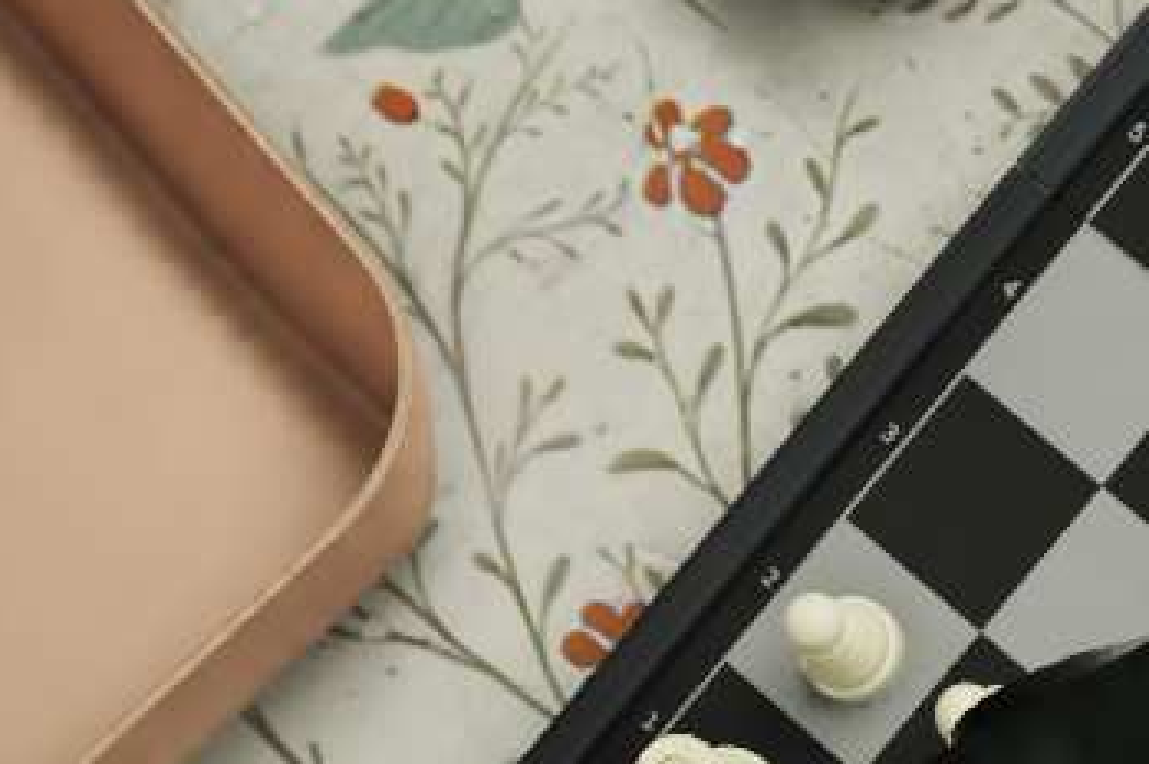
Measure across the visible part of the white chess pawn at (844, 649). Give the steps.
Real span: about 1.5 cm
Edges: (844, 596), (844, 701)
Span in pixels = 701 - 596 = 105 px
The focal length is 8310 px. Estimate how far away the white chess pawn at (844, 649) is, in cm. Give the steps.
Depth = focal length * real span / span in pixels = 8310 * 1.5 / 105 = 118.7 cm
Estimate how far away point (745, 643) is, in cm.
121.5
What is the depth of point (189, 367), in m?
1.278
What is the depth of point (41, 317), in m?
1.290
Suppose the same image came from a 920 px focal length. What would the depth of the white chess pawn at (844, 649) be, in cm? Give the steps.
Depth = focal length * real span / span in pixels = 920 * 1.5 / 105 = 13.1 cm
